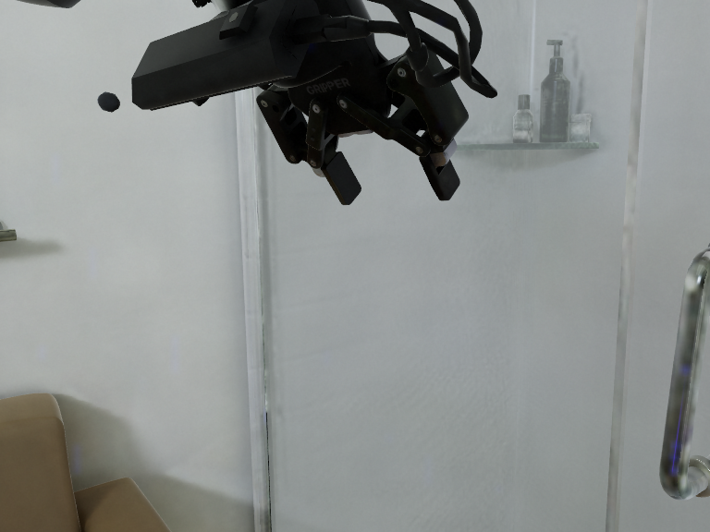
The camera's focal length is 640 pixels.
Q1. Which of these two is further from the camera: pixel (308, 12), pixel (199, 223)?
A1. pixel (199, 223)

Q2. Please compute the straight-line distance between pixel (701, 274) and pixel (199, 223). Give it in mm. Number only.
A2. 855

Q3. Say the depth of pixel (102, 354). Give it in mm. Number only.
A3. 1083

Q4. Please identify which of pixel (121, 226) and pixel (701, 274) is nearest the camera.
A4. pixel (701, 274)

